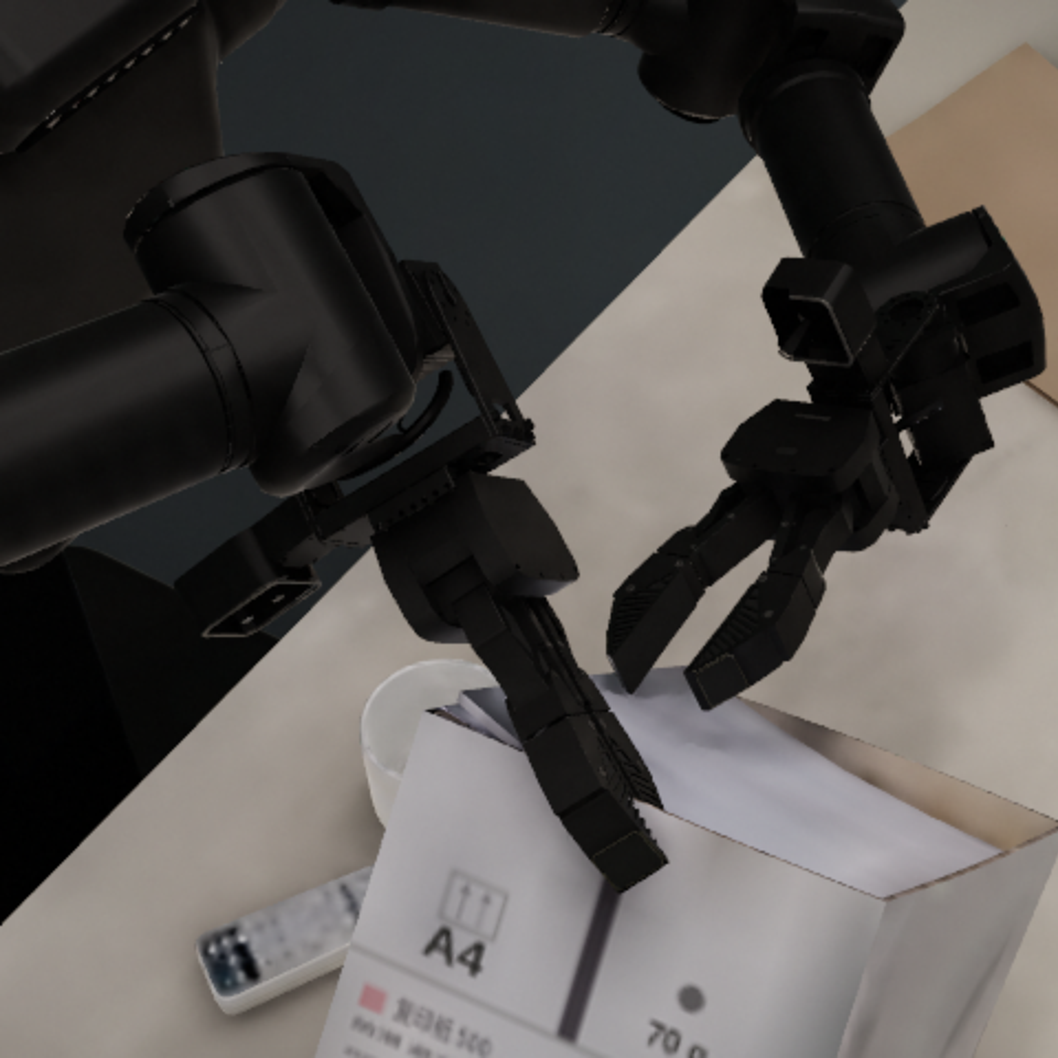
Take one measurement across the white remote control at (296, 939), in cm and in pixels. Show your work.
Real span: about 5.1 cm
Opposite edges: (281, 901), (312, 979)
Apparent span = sqrt((312 - 281)^2 + (979 - 901)^2) = 84 px
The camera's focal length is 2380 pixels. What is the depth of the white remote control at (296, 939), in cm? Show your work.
Distance = focal length * real span / apparent span = 2380 * 5.1 / 84 = 144.5 cm
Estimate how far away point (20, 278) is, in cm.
123.6
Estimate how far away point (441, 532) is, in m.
1.014
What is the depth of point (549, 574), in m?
1.037
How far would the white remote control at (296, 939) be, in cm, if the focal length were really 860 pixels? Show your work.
Distance = focal length * real span / apparent span = 860 * 5.1 / 84 = 52.2 cm
